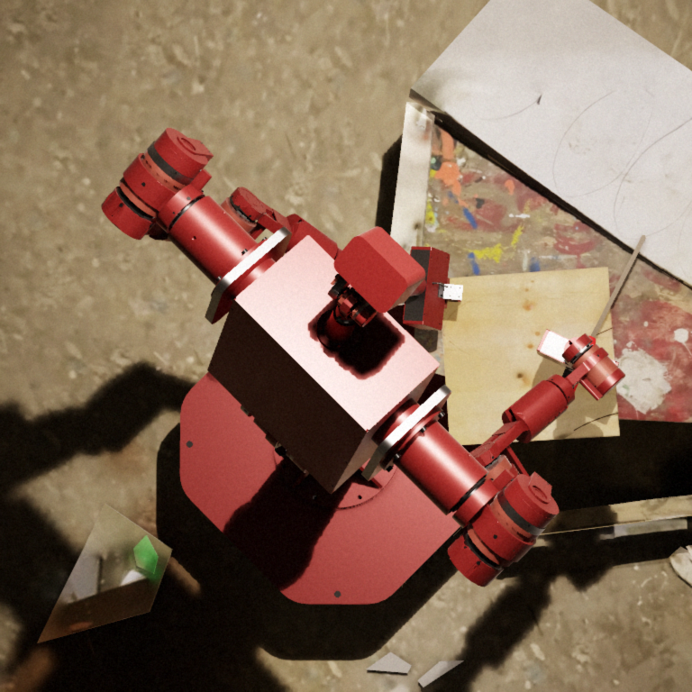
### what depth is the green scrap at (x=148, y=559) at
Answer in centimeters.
491 cm.

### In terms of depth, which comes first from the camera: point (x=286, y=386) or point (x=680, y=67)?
Point (x=286, y=386).

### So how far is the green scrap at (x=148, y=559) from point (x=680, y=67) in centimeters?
147 cm.

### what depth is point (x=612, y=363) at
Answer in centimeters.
411 cm.

